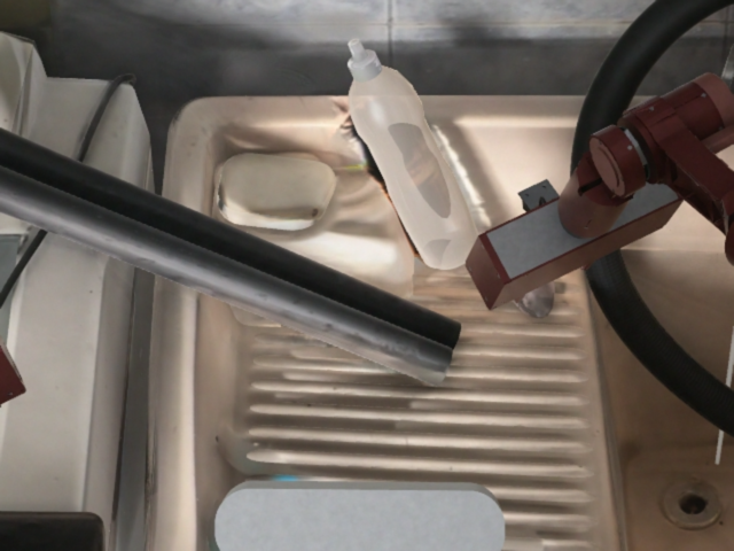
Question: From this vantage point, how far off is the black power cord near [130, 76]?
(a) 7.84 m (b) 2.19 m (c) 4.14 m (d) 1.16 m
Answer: b

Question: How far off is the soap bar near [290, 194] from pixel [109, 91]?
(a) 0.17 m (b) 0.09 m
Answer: a

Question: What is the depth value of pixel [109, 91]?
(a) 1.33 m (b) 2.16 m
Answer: b

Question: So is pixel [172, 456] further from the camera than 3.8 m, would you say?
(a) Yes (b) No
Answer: b

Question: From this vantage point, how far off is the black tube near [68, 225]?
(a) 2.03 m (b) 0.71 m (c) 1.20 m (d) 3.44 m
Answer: a

